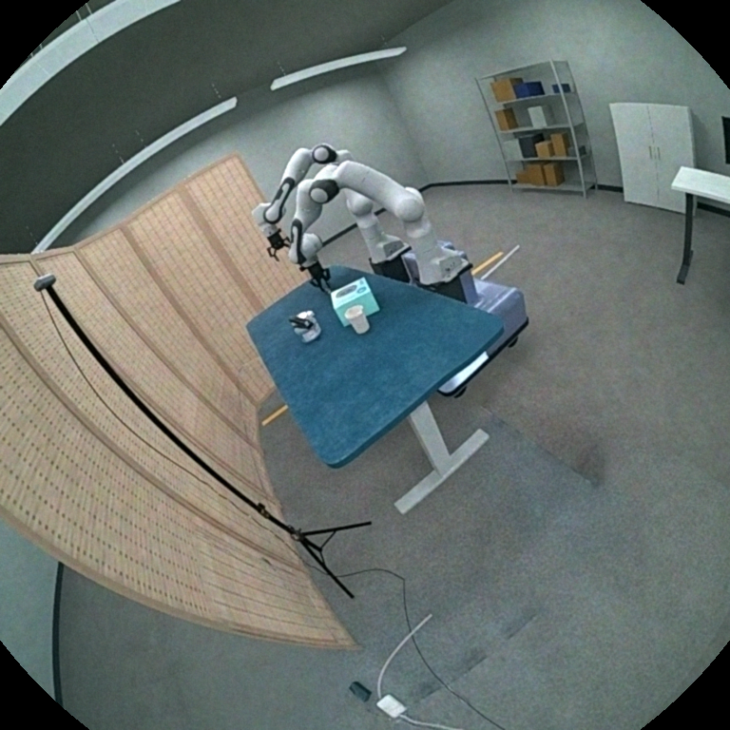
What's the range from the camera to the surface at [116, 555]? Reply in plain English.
The depth is 405 millimeters.
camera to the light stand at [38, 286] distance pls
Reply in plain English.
I'd say 401 millimeters.
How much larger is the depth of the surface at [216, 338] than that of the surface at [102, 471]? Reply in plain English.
The surface at [216, 338] is farther by 1524 millimeters.
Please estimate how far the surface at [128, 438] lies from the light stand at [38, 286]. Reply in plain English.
Somewhere around 539 millimeters.
